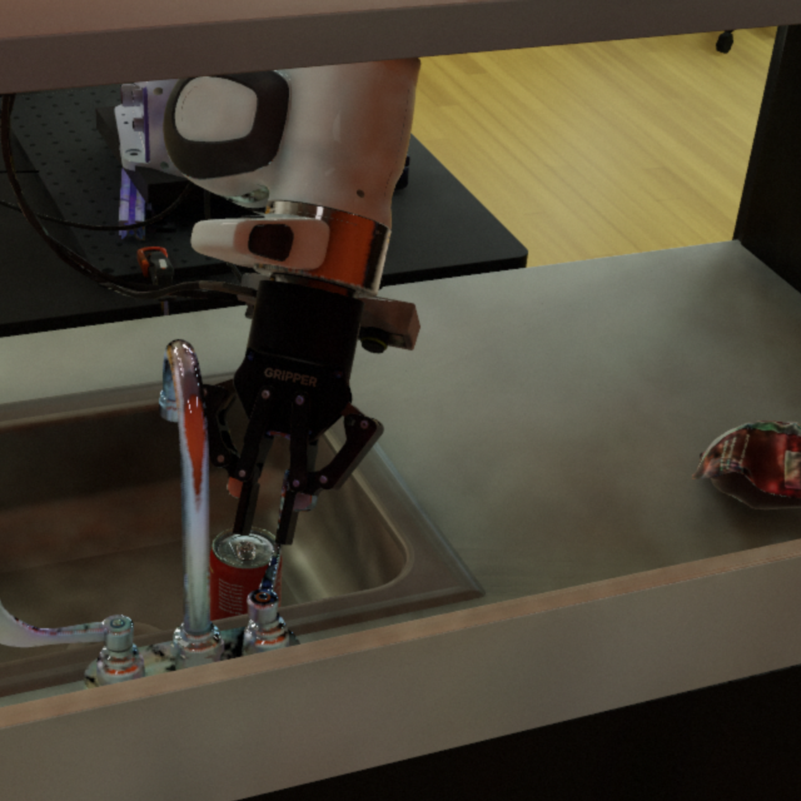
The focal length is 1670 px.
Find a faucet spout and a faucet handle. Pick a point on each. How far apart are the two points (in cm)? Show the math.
Faucet spout: at (178, 393), depth ≈ 101.4 cm
Faucet handle: at (119, 628), depth ≈ 108.8 cm
Difference across the image ≈ 15.2 cm
Depth difference = 108.8 - 101.4 = 7.4 cm
Total distance = sqrt(difference across the image^2 + depth difference^2) = sqrt(15.2^2 + 7.4^2) = 16.9 cm
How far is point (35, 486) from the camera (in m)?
1.43
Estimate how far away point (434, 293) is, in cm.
162.9
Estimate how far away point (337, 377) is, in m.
1.15
